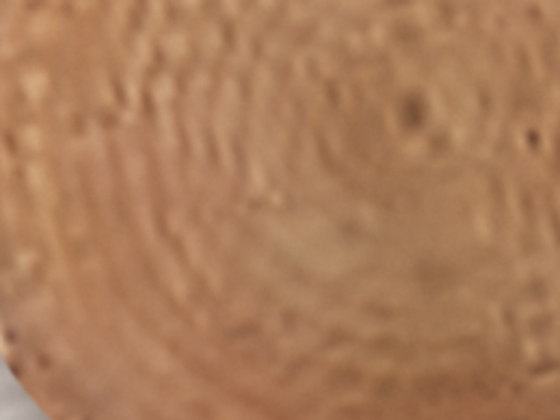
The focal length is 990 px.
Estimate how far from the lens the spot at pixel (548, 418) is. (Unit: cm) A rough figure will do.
About 17 centimetres.
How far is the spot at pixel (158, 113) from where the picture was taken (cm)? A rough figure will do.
About 17 centimetres.
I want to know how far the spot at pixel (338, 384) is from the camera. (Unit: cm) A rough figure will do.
About 17 centimetres.
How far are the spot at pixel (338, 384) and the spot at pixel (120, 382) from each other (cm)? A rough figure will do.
About 4 centimetres.
